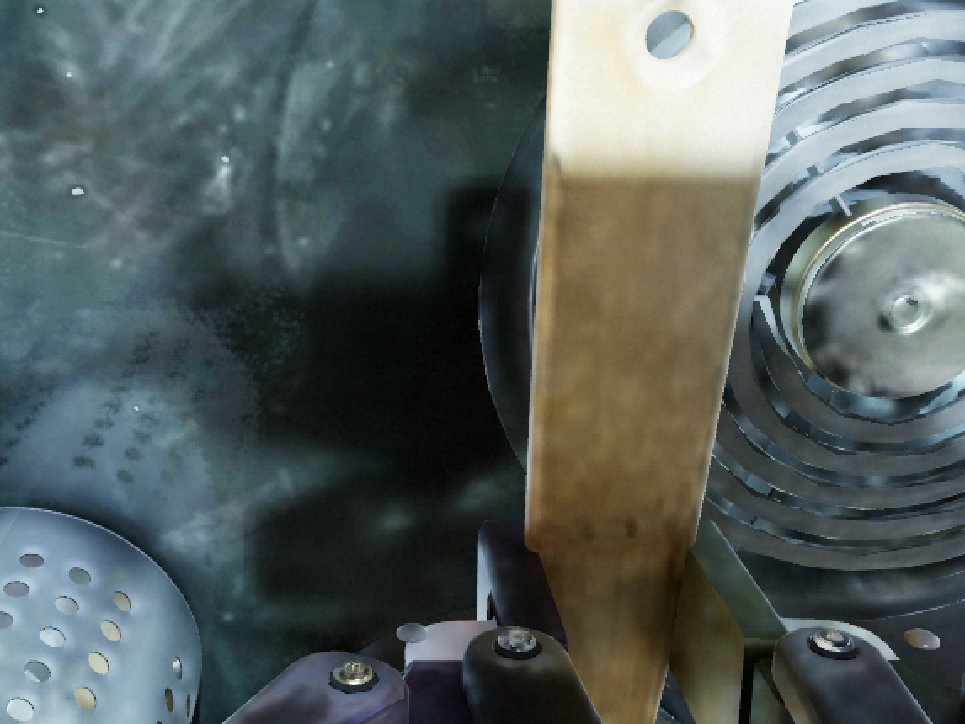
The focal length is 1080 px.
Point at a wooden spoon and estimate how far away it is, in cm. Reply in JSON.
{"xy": [681, 142], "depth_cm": 12.4}
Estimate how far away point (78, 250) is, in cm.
33.3
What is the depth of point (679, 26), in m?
0.303
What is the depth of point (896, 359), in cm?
32.4
